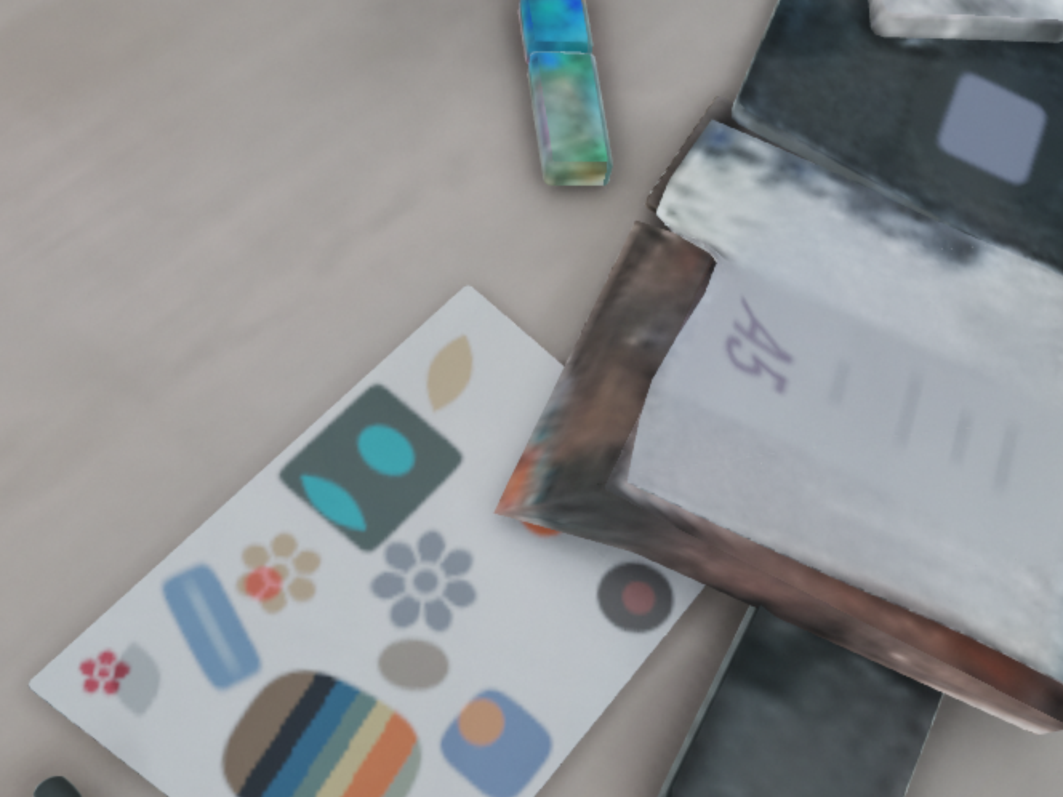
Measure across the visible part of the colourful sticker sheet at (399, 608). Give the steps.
Physical span ≈ 14.2 cm
Endpoints: (246, 484), (572, 749)
Apparent span = √((572 - 246)² + (749 - 484)²) = 420 px
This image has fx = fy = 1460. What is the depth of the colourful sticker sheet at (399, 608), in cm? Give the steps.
Depth = focal length · physical span / apparent span = 1460 · 14.2 / 420 = 49.4 cm
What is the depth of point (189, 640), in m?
0.47
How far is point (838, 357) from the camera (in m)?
0.54
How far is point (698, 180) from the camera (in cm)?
57.1
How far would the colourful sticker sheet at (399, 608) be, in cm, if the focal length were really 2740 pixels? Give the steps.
Depth = focal length · physical span / apparent span = 2740 · 14.2 / 420 = 92.6 cm
